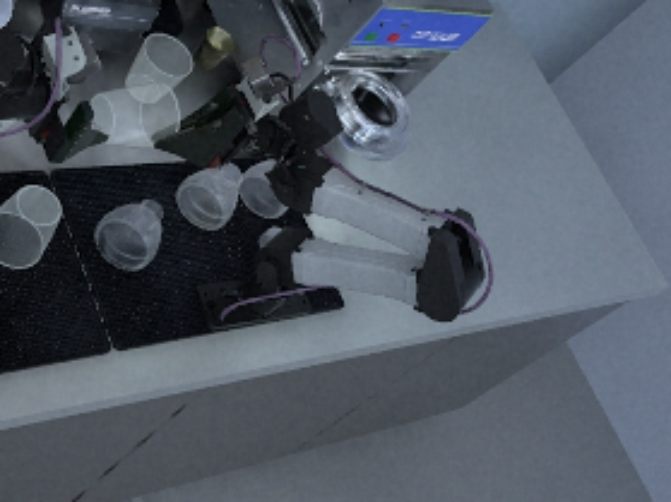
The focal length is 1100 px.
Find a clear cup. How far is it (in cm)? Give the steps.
Position in the image: (145, 111)
Edge pixels: (131, 86), (140, 148)
Apparent size = √((140 - 131)² + (148 - 86)²) = 63 px
Real size ≈ 8.1 cm
Distance from the camera = focal length · real size / apparent size = 1100 · 8.1 / 63 = 141.4 cm
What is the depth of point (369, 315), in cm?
184.1
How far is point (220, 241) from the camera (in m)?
1.741
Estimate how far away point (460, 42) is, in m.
1.901
